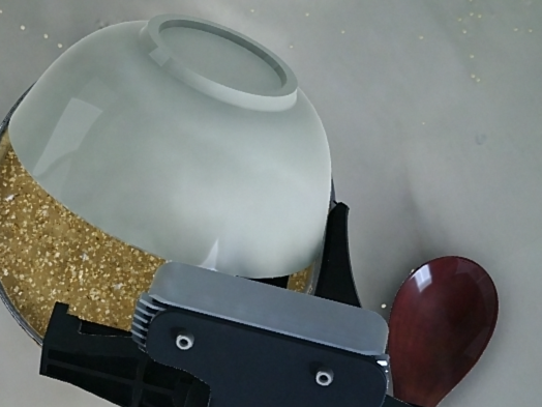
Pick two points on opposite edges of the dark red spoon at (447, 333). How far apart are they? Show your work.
Actual span ≈ 4.1 cm
Edge pixels: (390, 314), (486, 346)
Span in pixels = sqrt((486 - 390)^2 + (346 - 314)^2) = 101 px
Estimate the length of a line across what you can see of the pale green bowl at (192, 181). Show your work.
Actual span ≈ 11.1 cm
Edge pixels: (46, 69), (327, 210)
Span in pixels = sqrt((327 - 46)^2 + (210 - 69)^2) = 314 px
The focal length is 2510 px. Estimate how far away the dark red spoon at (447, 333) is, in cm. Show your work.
Depth = focal length * actual span / span in pixels = 2510 * 4.1 / 101 = 101.9 cm
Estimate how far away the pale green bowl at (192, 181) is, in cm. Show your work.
Depth = focal length * actual span / span in pixels = 2510 * 11.1 / 314 = 88.7 cm
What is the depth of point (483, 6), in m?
1.051
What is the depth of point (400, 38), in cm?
104.8
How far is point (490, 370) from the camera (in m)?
1.026
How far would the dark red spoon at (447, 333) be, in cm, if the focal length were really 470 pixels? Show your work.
Depth = focal length * actual span / span in pixels = 470 * 4.1 / 101 = 19.1 cm
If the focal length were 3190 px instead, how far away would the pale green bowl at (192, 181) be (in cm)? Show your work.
Depth = focal length * actual span / span in pixels = 3190 * 11.1 / 314 = 112.8 cm
